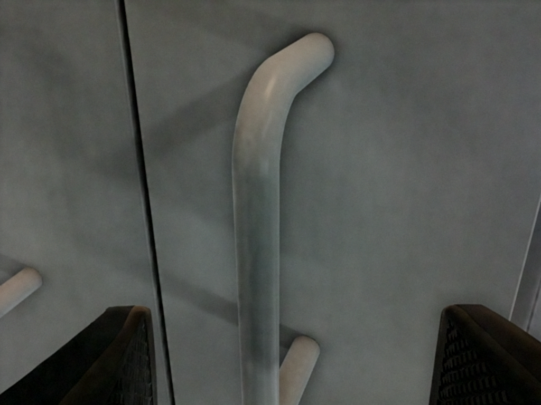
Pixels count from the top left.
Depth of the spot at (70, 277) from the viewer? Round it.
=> 14 cm or so.
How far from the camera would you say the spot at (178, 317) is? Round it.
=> About 13 cm.
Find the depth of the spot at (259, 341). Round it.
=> I'd estimate 8 cm.
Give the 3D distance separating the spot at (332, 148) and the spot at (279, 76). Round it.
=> Somewhere around 3 cm.
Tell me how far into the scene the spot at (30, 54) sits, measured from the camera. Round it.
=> The spot at (30, 54) sits about 11 cm away.
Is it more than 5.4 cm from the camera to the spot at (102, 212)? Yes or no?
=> Yes.
